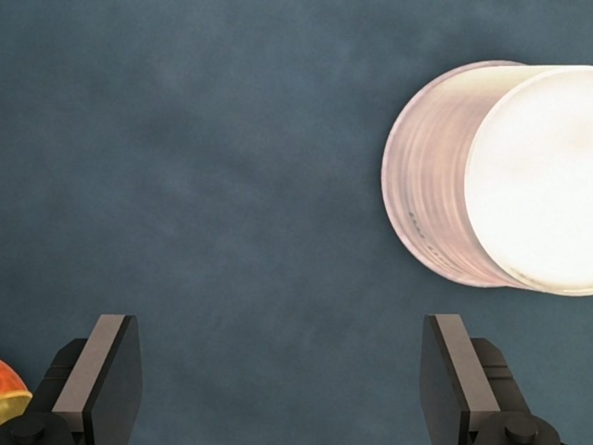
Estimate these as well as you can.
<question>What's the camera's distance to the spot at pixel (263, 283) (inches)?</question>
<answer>Estimated at 10.4 inches.</answer>
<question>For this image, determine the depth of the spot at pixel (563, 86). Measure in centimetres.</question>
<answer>About 18.3 centimetres.</answer>
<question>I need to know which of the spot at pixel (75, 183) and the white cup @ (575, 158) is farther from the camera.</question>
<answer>My answer is the spot at pixel (75, 183).</answer>
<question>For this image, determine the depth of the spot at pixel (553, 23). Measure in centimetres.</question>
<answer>Close to 25.7 centimetres.</answer>
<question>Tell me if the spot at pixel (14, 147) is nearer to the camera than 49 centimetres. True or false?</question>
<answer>true</answer>
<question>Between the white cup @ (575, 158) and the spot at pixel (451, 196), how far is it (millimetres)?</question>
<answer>About 30 millimetres apart.</answer>
